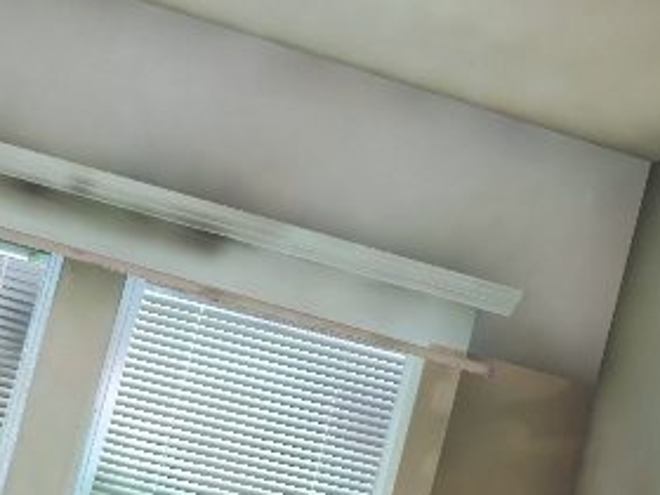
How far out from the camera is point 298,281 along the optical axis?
284.7 centimetres

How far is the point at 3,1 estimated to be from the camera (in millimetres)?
2736

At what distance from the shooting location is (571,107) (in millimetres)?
2753

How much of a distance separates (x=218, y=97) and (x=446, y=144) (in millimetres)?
487

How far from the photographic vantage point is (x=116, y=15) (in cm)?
278.9

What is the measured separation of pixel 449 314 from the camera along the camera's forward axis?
2925 millimetres

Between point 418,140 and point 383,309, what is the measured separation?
359mm

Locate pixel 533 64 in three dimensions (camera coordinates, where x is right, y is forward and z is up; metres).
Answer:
(0.357, 2.510, 0.320)

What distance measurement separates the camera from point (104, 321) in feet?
9.036

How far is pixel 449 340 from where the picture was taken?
2.923 meters

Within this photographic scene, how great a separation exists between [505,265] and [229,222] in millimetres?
601

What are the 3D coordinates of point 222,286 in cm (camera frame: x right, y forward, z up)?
(-21.3, 280.9, -7.7)

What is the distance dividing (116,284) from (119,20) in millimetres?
518

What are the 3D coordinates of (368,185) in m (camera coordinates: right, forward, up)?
(0.079, 2.909, 0.127)

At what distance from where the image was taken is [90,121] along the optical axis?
2772 millimetres

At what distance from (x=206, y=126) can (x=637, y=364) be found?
99.2cm

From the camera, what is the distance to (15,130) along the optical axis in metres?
2.735
